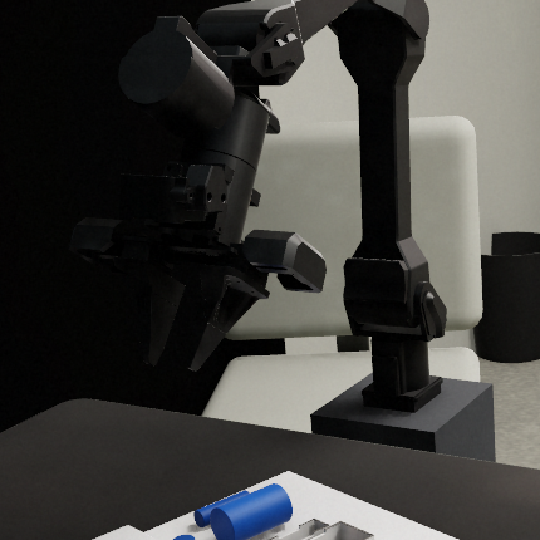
> What width must the gripper clear to close on the large blue cylinder at pixel [261, 513]? Give it in inches. Leave out the unit.
1.3
> length the large blue cylinder at pixel [261, 513] please
Give it in inches. Leave out the unit.
2.6
